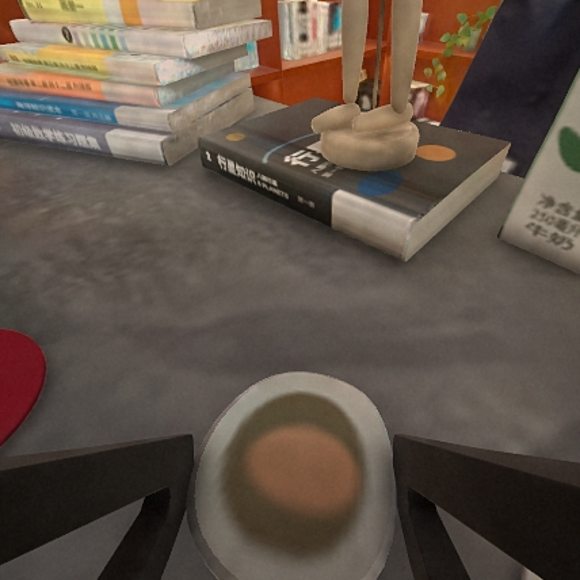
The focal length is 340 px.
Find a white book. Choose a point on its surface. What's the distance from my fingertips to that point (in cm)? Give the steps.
Where the fingertips would meet: pixel (293, 460), depth ≈ 9.0 cm
White book: pixel (247, 29), depth ≈ 37.7 cm
Forward = object depth - fingertip depth = 37.7 - 9.0 = 28.7 cm
Right of the fingertips ≈ -6.9 cm
Down from the fingertips ≈ -34.4 cm
Distance = √(forward² + right² + down²) = √(28.7² + (-6.9)² + (-34.4)²) = 45.3 cm
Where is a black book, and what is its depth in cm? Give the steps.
Position in the image: (290, 168)
Edge pixels: (196, 141), (468, 204)
Apparent span = √((468 - 196)² + (204 - 141)²) = 279 px
Actual span ≈ 22.6 cm
Distance = focal length × actual span / apparent span = 340 × 22.6 / 279 = 27.5 cm
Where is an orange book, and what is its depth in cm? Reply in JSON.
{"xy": [111, 91], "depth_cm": 32.3}
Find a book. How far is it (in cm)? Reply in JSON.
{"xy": [224, 115], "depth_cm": 38.0}
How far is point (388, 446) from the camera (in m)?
0.093
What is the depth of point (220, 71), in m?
0.392
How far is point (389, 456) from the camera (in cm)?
9.1
